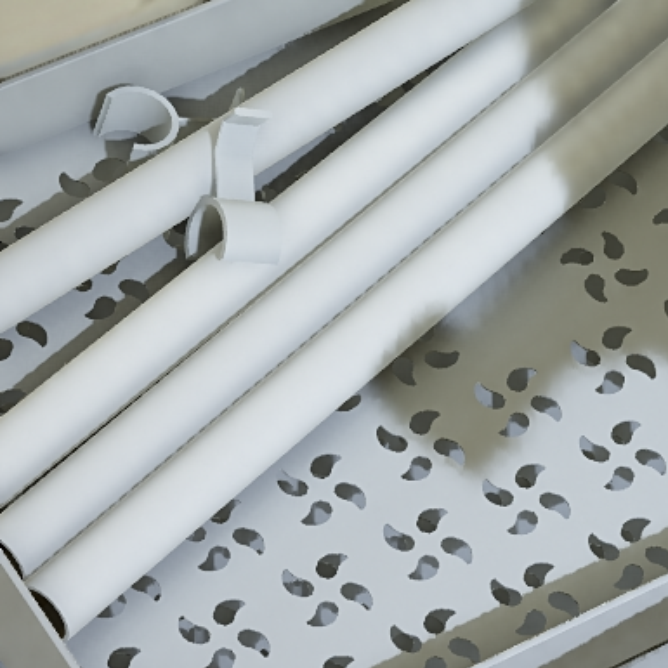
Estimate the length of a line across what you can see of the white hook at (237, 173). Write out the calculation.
Physical span ≈ 3.8 cm
Opposite edges: (232, 259), (241, 107)
Apparent span = √((241 − 232)² + (259 − 107)²) = 152 px
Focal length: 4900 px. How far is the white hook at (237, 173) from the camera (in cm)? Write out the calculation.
Depth = focal length × physical span ÷ apparent span = 4900 × 3.8 ÷ 152 = 122.5 cm
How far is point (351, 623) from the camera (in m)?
1.185
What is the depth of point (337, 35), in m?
1.286
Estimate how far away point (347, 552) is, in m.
1.196
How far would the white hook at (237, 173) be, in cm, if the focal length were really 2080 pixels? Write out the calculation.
Depth = focal length × physical span ÷ apparent span = 2080 × 3.8 ÷ 152 = 52.0 cm
